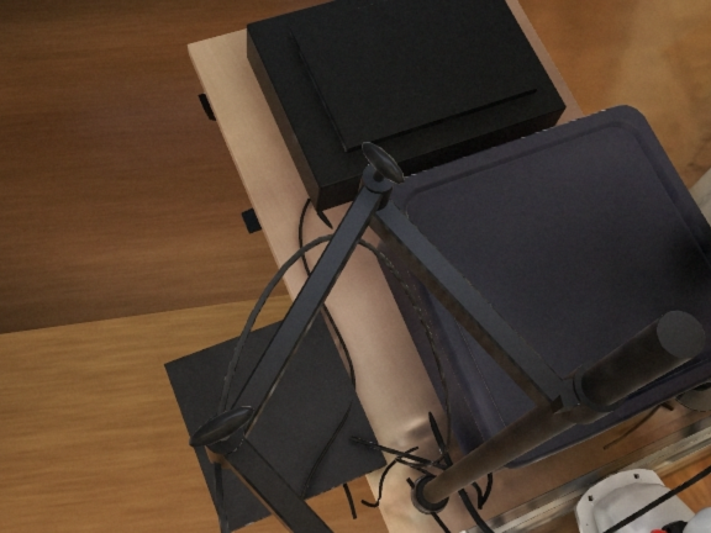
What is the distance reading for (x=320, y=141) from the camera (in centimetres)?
129.7

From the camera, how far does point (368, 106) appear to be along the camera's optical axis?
4.294ft

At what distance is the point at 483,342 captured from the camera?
628mm

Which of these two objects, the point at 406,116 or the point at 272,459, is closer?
the point at 272,459

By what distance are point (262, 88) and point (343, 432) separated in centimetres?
59.1

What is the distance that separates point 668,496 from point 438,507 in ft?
1.397

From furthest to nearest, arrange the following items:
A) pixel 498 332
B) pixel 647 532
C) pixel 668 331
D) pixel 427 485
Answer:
pixel 427 485, pixel 647 532, pixel 498 332, pixel 668 331

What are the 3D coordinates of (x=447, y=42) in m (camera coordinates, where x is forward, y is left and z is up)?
(1.372, -0.150, 0.366)

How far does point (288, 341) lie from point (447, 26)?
3.126 feet

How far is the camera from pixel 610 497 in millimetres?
1146

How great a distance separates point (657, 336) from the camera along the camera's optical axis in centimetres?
49.0

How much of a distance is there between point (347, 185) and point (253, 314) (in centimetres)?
72.0

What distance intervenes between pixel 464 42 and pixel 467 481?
739mm

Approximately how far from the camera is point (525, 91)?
1354mm

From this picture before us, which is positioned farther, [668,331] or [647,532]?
[647,532]

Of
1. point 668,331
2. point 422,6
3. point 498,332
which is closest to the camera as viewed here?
point 668,331

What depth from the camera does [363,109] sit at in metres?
1.306

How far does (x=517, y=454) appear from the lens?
2.607 feet

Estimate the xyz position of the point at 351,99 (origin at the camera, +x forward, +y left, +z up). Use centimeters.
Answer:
(131.0, 0.7, 26.1)

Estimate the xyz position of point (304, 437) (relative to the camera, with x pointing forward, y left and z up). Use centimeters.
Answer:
(119.8, 7.3, -24.4)

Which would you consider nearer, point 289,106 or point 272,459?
point 272,459

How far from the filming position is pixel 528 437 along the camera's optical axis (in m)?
0.734

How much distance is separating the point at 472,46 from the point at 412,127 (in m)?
0.191
